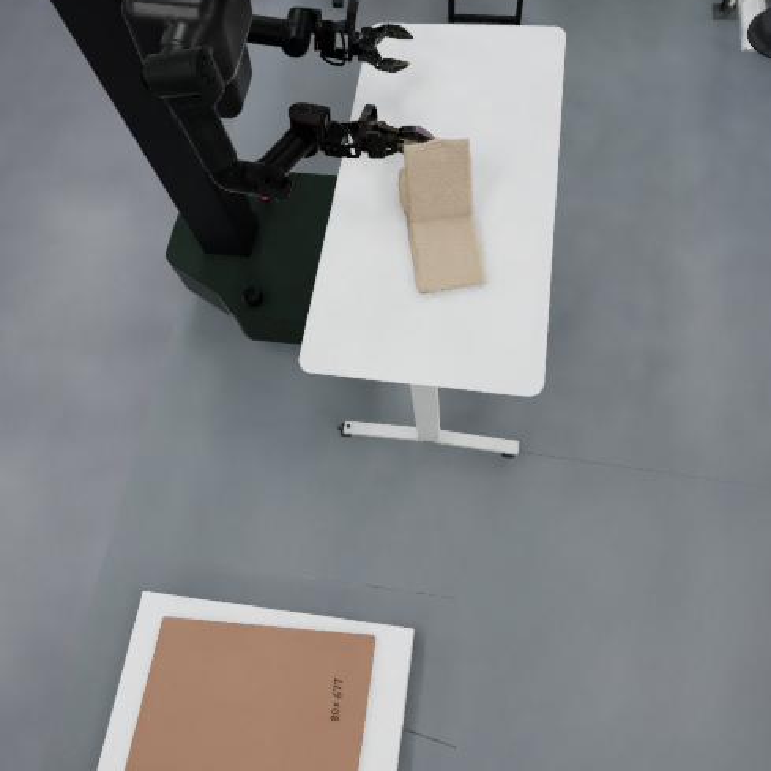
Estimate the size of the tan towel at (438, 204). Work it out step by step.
Actual size ≈ 37.6 cm
Endpoints: (430, 140), (449, 289)
Size in the image = √((449 - 430)² + (289 - 140)²) = 150 px
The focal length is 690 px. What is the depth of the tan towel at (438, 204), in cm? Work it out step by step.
Depth = focal length · actual size / size in the image = 690 · 37.6 / 150 = 173.0 cm
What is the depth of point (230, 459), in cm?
245.3
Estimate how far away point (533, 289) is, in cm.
172.1
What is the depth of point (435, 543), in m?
2.263
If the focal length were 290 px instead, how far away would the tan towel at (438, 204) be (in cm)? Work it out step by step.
Depth = focal length · actual size / size in the image = 290 · 37.6 / 150 = 72.7 cm
